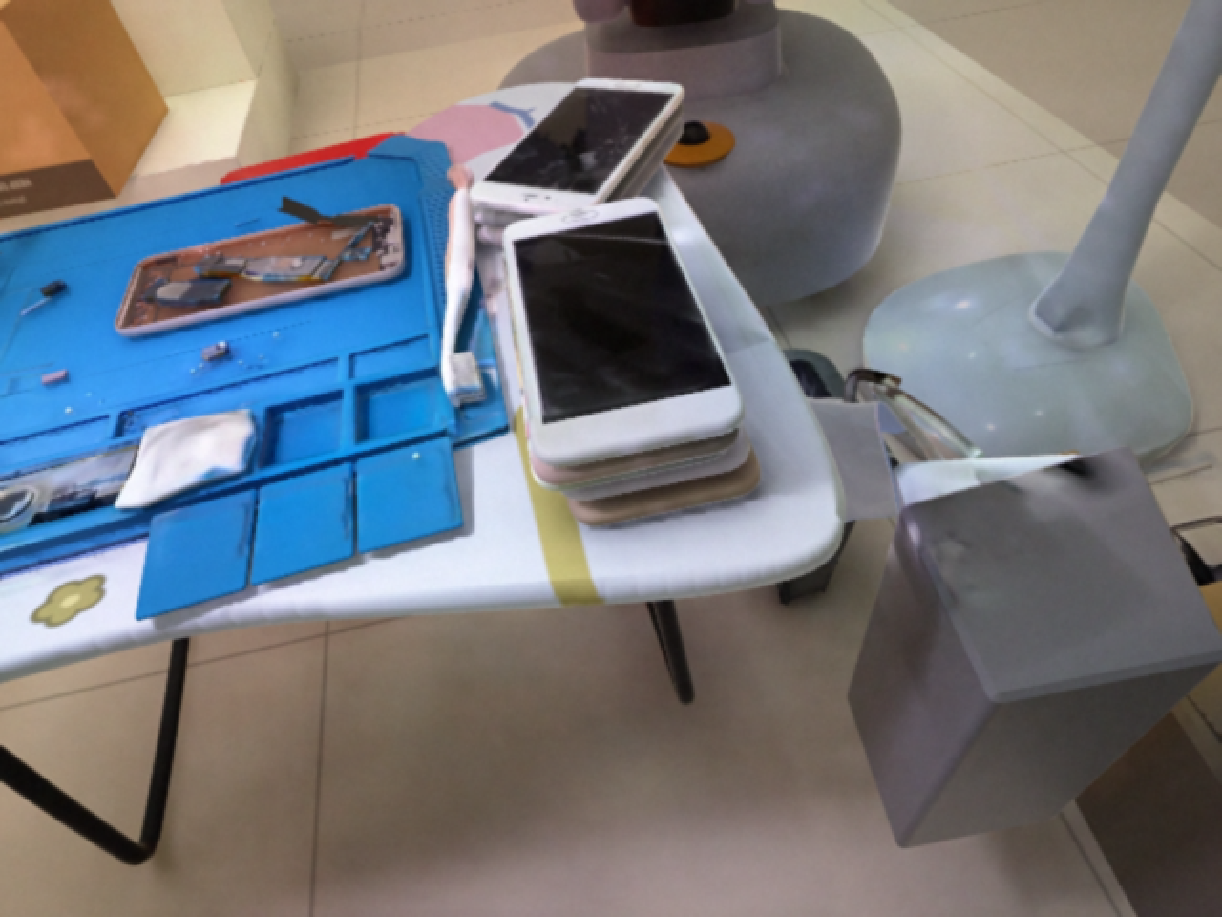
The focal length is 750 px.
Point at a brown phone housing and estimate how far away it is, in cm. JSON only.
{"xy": [344, 228], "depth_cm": 45.1}
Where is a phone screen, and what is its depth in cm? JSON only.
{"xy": [617, 333], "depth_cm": 29.0}
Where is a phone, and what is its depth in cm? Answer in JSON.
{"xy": [581, 149], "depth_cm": 42.9}
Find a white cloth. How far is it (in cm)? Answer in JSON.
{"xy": [157, 478], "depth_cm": 30.1}
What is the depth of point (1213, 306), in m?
0.976
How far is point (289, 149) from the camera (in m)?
1.533
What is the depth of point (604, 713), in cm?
68.9
